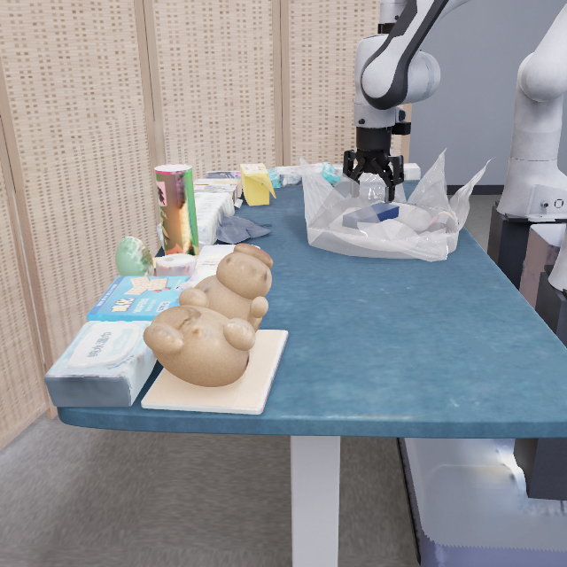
Of the two, the brown capybara plush at (x=221, y=352) and the translucent plastic bag at (x=332, y=213), the farther is the translucent plastic bag.
The z-distance from the camera to the yellow snack bag at (x=258, y=192) is 1.66m.
In terms of distance to the camera, between point (x=133, y=123) and the grey-blue cloth at (x=232, y=224) the larger belongs to point (x=133, y=123).
